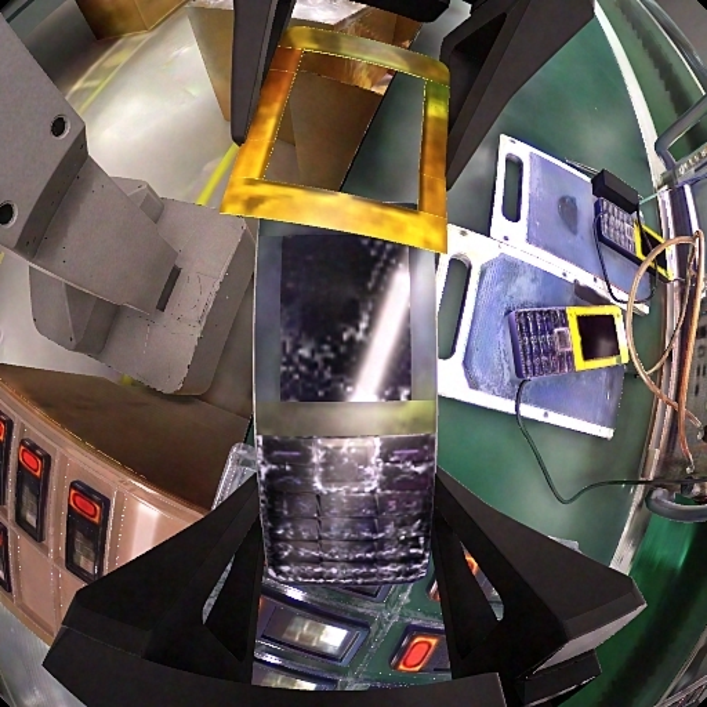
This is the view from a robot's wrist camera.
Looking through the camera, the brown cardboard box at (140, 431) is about 410 mm away.
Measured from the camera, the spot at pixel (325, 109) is 622 mm away.
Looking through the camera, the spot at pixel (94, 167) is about 362 mm away.
